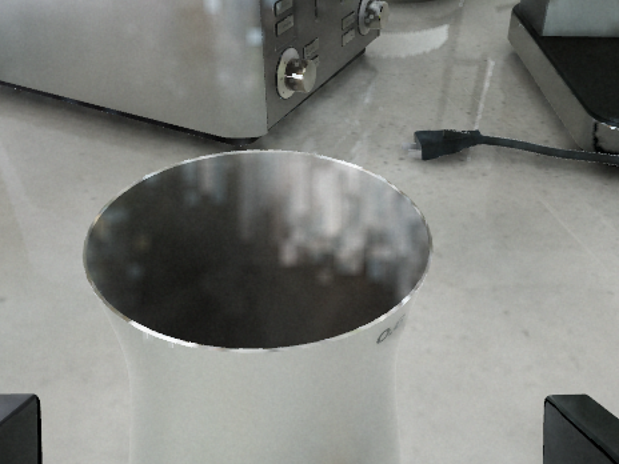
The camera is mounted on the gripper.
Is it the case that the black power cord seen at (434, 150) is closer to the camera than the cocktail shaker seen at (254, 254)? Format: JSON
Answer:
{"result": false}
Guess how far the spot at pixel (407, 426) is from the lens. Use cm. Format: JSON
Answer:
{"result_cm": 33.7}
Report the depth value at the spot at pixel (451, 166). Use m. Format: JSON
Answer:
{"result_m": 0.533}
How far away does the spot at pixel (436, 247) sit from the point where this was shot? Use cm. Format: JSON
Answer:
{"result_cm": 45.1}
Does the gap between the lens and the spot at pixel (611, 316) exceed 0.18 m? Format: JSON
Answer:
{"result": true}
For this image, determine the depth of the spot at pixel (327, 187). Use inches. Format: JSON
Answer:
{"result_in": 8.3}
